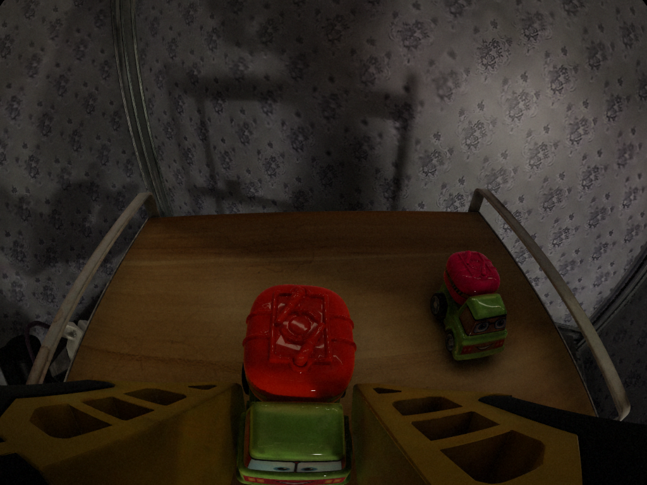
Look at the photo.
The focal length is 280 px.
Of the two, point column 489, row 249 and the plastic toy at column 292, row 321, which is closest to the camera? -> plastic toy at column 292, row 321
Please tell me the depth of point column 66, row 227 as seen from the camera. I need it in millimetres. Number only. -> 424
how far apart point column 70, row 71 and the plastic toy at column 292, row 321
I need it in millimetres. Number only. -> 679
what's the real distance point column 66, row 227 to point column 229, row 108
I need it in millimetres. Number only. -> 450
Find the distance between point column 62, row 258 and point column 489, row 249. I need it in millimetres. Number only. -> 753
